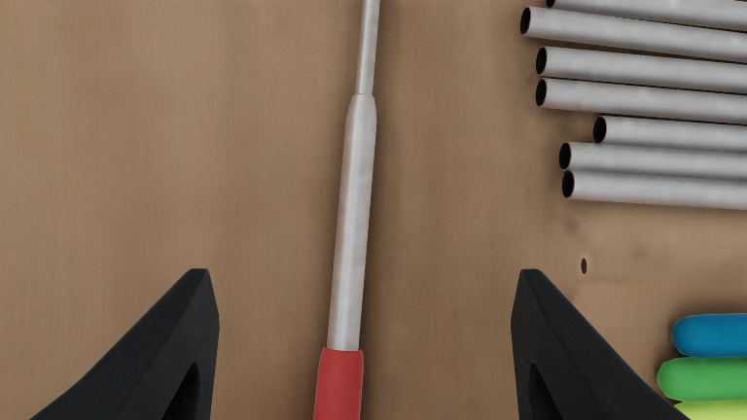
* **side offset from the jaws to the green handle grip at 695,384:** right by 4 inches
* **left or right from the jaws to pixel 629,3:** right
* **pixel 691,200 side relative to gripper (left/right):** right
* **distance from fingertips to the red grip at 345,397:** 3 inches
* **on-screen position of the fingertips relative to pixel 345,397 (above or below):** above
